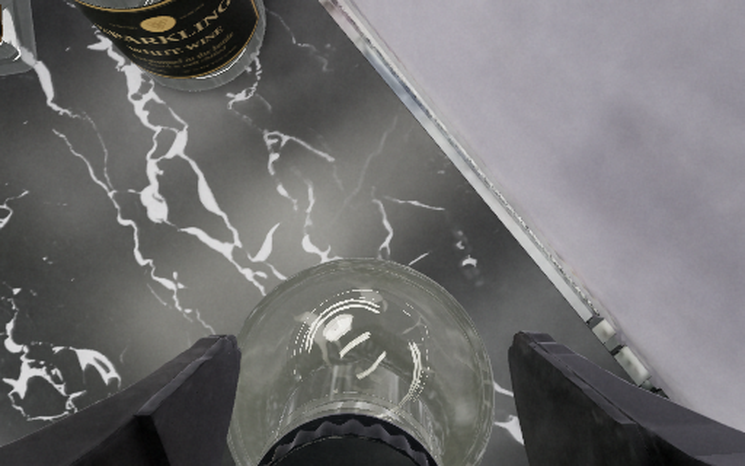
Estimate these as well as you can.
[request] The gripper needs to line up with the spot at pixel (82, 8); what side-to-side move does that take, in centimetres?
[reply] Left: 11.8 centimetres
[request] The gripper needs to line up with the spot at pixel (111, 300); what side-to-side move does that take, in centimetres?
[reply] Left: 14.2 centimetres
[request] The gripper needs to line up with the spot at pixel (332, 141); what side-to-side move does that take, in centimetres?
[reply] Left: 2.3 centimetres
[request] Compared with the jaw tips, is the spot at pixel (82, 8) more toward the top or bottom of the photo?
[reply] Top
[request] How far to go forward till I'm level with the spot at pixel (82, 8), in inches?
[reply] 6.3 inches
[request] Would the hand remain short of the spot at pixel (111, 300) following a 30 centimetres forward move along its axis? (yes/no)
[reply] No
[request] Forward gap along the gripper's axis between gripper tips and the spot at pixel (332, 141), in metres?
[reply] 0.194 metres
